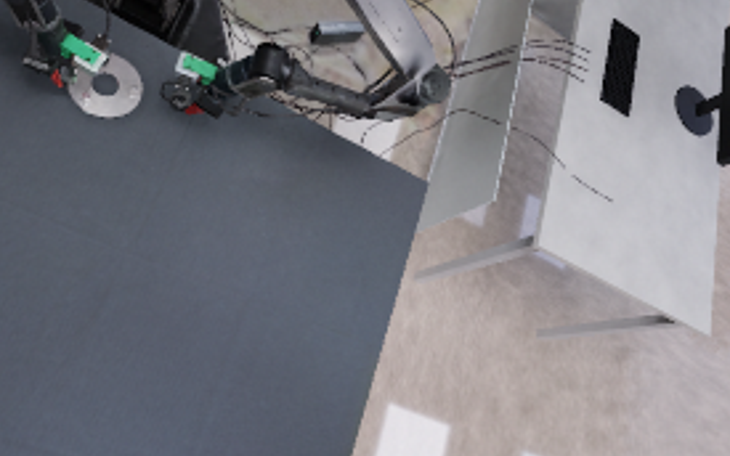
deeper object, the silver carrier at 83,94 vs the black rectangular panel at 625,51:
black rectangular panel
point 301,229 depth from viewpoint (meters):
1.3
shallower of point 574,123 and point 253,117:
point 253,117
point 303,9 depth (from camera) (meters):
2.5
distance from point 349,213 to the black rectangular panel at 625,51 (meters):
1.4
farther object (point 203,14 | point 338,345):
point 203,14
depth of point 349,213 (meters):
1.4
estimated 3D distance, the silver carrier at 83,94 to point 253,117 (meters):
0.3
